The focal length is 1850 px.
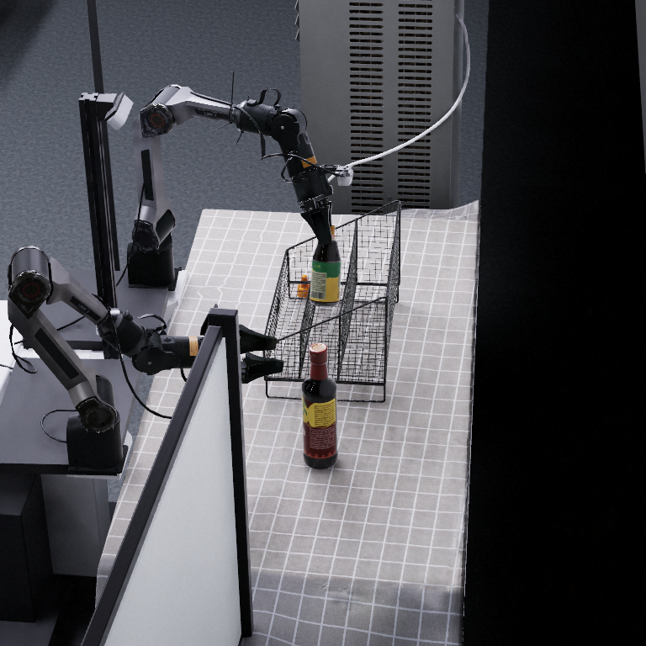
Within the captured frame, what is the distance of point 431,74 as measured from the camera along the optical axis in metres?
4.004

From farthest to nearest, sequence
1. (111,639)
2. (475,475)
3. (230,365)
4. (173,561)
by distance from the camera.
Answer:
1. (475,475)
2. (230,365)
3. (173,561)
4. (111,639)

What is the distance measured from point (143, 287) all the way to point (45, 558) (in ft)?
1.927

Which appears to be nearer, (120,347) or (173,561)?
(173,561)

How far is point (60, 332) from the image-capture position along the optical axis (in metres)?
3.629

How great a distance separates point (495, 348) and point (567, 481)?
58.9 centimetres

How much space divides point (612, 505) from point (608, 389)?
47.7 centimetres

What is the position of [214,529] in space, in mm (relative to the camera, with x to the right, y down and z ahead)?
(-157, 300, 2690)

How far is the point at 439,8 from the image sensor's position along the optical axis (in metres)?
3.918

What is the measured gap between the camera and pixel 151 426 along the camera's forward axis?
134.91 inches

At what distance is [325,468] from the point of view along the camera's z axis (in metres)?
3.305

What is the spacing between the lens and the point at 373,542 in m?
3.142

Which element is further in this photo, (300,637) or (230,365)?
(300,637)

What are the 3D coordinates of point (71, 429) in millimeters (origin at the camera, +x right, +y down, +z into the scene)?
(-439, 186, 3239)

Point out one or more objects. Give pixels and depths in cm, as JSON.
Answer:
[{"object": "dark seasoning bottle", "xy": [319, 447], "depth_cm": 327.7}, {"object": "black wire rack", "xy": [348, 299], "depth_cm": 356.8}]

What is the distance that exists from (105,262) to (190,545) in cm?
104.3

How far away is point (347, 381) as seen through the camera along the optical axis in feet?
11.350

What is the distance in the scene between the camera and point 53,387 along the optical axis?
347.9cm
